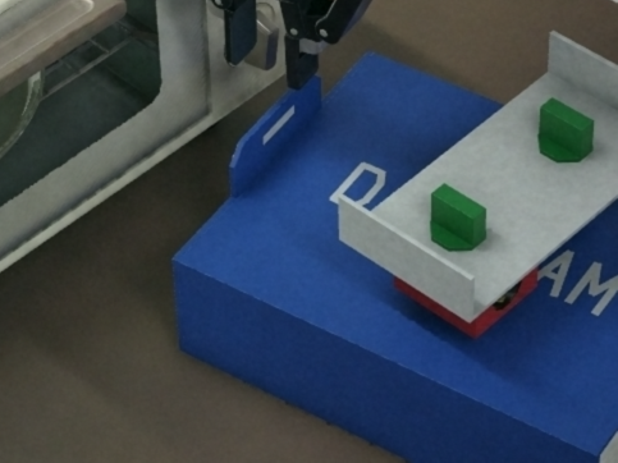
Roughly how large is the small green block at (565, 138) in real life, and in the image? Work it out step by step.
Actual size: about 2.9 cm
Edges: (565, 104), (565, 162)
Apparent size = 162 - 104 = 58 px
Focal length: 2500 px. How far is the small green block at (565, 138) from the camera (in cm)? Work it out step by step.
Distance from the camera = focal length * actual size / apparent size = 2500 * 2.9 / 58 = 125.0 cm
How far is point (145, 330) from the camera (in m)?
1.350
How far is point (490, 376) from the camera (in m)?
1.218
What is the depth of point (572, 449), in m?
1.186
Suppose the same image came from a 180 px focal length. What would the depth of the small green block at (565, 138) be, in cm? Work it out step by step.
Distance from the camera = focal length * actual size / apparent size = 180 * 2.9 / 58 = 9.0 cm
